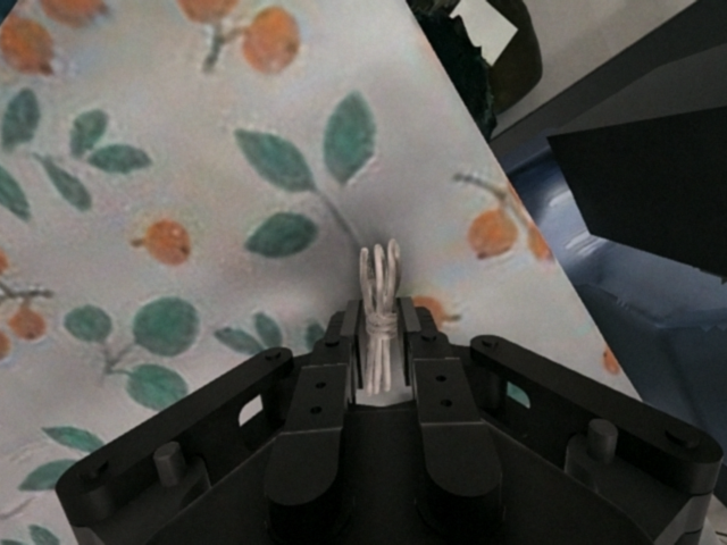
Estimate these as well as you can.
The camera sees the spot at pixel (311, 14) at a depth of 13.7 cm.
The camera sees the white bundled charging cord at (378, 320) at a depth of 15.2 cm.
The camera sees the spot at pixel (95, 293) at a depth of 17.4 cm.
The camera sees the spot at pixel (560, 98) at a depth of 63.5 cm.
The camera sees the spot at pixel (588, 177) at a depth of 37.0 cm.
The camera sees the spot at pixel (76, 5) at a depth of 13.9 cm.
